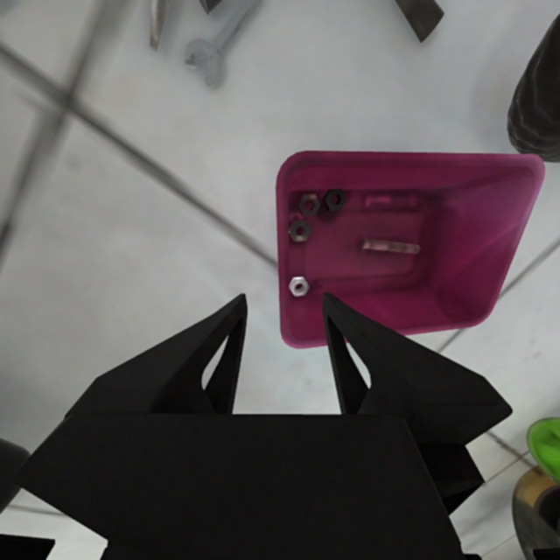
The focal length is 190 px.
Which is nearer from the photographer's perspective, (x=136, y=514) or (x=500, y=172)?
(x=136, y=514)

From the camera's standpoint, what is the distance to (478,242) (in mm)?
166

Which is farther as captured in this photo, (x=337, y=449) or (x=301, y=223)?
(x=301, y=223)

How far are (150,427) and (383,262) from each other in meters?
0.22

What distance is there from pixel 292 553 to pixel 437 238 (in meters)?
0.25

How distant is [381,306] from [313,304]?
0.07 m

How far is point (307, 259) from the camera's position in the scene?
0.611 feet

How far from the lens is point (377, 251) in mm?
195

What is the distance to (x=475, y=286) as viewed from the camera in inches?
6.75

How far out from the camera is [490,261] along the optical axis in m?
0.16

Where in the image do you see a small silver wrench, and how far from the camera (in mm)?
[226,34], 125 mm

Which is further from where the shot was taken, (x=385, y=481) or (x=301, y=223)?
(x=301, y=223)

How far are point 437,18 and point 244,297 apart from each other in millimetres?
233

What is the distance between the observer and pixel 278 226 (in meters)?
0.12

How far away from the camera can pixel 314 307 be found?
0.19 meters

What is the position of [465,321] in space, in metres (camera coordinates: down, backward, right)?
(0.037, -0.167, 0.165)

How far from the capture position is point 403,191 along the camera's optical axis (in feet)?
0.59

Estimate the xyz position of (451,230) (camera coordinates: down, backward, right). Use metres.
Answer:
(-0.049, -0.185, 0.168)
